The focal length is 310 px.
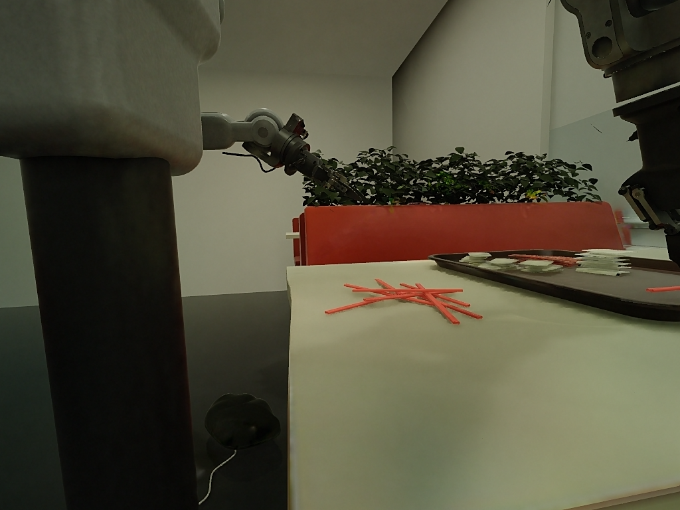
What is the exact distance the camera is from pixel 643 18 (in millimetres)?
257

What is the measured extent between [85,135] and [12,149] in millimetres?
71

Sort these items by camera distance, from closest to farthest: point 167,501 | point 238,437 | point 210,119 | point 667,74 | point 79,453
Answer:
point 667,74 < point 79,453 < point 167,501 < point 210,119 < point 238,437

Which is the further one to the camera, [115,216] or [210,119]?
[210,119]

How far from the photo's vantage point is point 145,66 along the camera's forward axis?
0.289 metres

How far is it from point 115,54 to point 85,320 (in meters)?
0.235

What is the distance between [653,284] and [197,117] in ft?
2.038

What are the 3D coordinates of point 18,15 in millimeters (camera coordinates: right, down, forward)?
(-233, -174, 227)

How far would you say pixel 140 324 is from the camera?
32.0 centimetres

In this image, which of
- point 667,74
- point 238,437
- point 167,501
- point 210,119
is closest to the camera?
point 667,74

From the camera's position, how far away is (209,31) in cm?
40.7

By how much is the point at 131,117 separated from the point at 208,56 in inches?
9.09

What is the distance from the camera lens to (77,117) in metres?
0.243

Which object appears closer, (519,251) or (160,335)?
(160,335)

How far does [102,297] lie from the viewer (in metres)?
0.299

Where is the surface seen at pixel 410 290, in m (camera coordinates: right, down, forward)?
(0.083, 0.042, 0.368)

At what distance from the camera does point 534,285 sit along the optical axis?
0.376 m

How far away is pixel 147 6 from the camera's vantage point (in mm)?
295

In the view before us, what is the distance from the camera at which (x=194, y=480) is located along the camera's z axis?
1.308 feet

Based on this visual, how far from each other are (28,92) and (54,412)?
0.980 feet

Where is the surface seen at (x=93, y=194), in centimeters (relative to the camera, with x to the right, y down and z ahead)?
(-22.8, -5.6, 28.9)

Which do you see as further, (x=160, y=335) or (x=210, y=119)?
(x=210, y=119)

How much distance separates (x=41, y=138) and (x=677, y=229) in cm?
57.9
